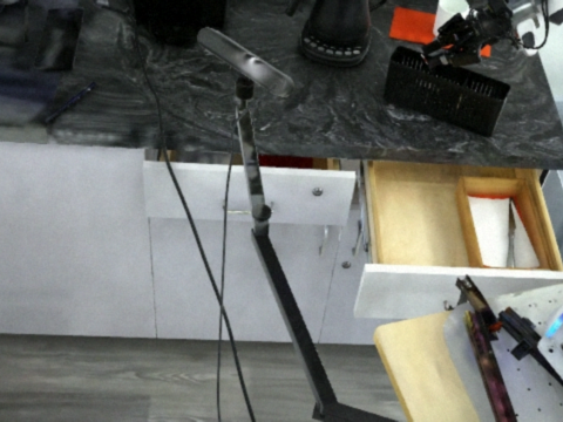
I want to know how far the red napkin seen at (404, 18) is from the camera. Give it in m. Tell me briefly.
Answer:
It's 2.05 m away.
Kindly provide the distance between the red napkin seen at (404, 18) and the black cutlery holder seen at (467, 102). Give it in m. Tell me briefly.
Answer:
0.40 m
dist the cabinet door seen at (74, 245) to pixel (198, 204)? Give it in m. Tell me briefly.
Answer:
My estimate is 0.37 m.
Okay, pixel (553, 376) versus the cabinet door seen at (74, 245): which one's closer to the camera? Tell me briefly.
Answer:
That's pixel (553, 376).
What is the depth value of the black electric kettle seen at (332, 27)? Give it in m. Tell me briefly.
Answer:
The depth is 1.88 m.
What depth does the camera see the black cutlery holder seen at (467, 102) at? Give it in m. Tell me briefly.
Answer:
It's roughly 1.75 m from the lens.
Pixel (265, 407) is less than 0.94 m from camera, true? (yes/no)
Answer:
no
